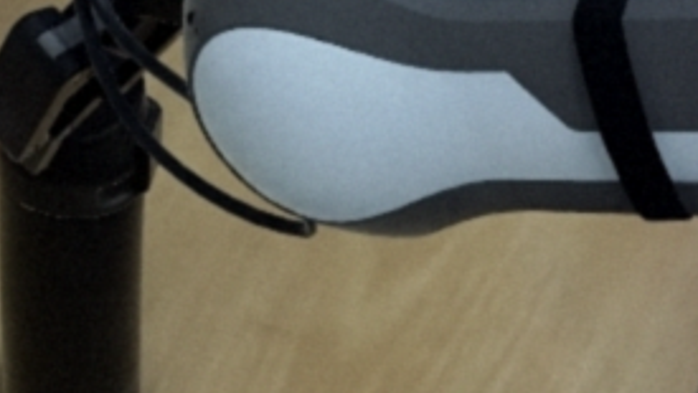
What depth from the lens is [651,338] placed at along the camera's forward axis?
1.273m

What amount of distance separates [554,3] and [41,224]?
483mm

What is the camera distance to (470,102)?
641mm

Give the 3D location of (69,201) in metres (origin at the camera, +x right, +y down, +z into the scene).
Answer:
(-0.115, 0.002, 1.052)

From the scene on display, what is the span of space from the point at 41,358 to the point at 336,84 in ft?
1.669

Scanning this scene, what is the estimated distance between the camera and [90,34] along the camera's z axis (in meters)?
0.839

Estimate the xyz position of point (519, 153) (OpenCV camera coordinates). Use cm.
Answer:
(4.3, -1.1, 64.3)

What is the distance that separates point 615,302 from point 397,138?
0.643 m

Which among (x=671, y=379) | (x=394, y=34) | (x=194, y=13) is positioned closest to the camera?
(x=394, y=34)

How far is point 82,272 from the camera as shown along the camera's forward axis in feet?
3.574

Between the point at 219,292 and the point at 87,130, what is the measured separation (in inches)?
9.94

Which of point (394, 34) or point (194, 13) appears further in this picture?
point (194, 13)

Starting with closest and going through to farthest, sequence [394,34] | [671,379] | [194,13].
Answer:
[394,34], [194,13], [671,379]

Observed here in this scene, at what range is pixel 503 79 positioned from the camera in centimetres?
63.2

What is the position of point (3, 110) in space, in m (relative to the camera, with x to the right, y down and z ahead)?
(-0.120, -0.030, 0.887)

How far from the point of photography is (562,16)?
61.6cm

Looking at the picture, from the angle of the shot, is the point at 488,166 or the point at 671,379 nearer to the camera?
the point at 488,166

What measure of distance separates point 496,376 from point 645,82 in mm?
652

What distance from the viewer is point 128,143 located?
1042mm

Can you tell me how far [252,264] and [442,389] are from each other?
118 millimetres

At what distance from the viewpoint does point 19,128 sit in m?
0.886

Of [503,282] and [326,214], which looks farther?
[503,282]

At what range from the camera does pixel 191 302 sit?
1262 mm
